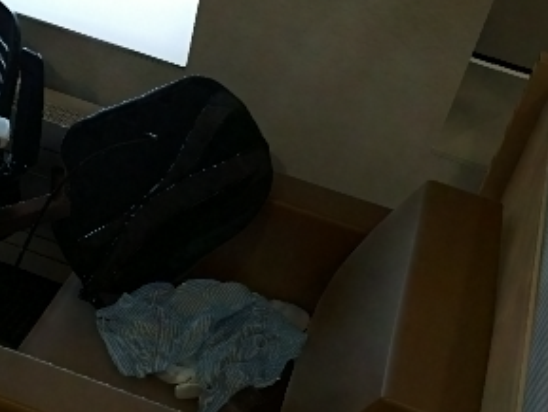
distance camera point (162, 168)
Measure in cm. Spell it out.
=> One hundred seventy-six centimetres
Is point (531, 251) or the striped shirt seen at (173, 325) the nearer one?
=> Point (531, 251)
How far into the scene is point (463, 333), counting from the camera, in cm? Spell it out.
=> One hundred thirty-eight centimetres
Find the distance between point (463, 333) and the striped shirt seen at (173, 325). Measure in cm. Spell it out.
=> Fifty-eight centimetres
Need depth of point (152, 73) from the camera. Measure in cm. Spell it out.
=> Two hundred one centimetres
